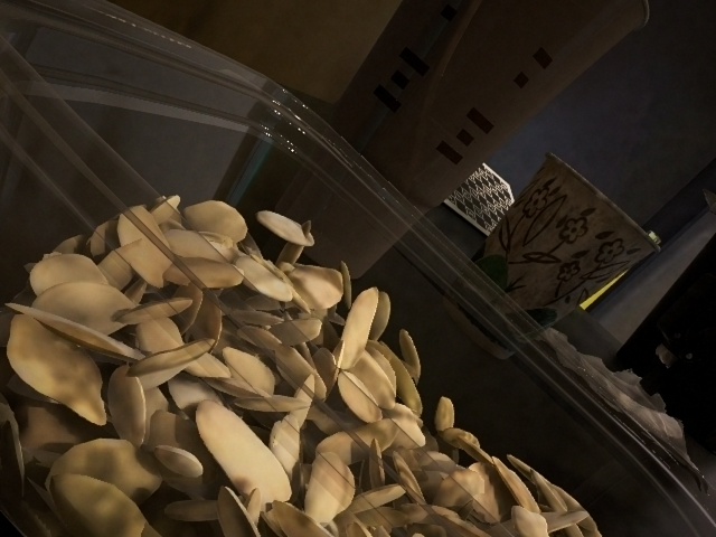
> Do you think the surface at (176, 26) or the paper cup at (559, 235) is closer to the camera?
The paper cup at (559, 235).
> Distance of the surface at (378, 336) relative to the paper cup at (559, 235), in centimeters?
Approximately 18.5 cm.
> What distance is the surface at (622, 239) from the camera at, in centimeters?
Approximately 31.1 cm.
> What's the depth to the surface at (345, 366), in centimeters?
Approximately 14.5 cm.
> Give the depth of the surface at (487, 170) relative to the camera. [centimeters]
Approximately 89.6 cm.
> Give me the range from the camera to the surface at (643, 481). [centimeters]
Approximately 37.2 cm.
